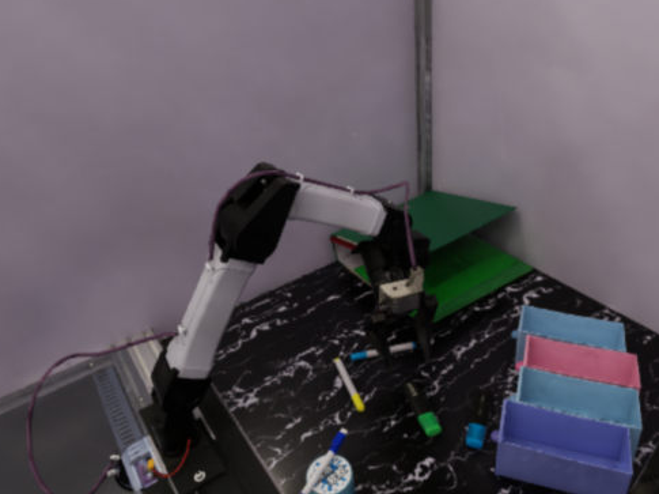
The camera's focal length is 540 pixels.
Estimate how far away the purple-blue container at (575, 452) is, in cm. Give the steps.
Actual span ≈ 10.1 cm
Edge pixels: (553, 488), (571, 415)
Apparent span = √((571 - 553)² + (488 - 415)²) = 75 px
Depth = focal length · actual span / apparent span = 540 · 10.1 / 75 = 72.7 cm
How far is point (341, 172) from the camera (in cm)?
125.8
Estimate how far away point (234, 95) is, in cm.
103.9
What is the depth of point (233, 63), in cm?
101.4
